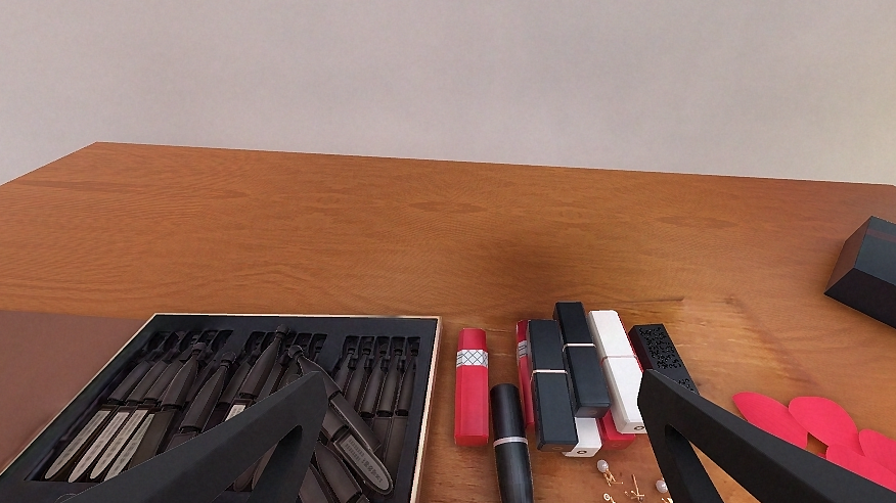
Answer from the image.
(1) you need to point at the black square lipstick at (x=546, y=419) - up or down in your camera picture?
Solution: down
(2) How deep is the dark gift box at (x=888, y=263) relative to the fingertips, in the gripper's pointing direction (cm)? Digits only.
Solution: 19
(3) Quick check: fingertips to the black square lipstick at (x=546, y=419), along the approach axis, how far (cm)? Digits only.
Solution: 5
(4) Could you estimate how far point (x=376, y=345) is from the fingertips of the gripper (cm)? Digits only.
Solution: 16
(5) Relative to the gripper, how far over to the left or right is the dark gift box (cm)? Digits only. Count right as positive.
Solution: 36
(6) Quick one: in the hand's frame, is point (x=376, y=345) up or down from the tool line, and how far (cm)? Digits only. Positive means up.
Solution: -8
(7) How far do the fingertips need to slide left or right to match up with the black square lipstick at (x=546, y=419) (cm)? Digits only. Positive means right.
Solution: 4
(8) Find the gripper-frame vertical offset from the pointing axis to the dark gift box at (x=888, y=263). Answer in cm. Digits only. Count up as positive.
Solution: -4
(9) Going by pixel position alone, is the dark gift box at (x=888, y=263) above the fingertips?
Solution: yes
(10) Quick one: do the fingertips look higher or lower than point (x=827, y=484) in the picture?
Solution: higher
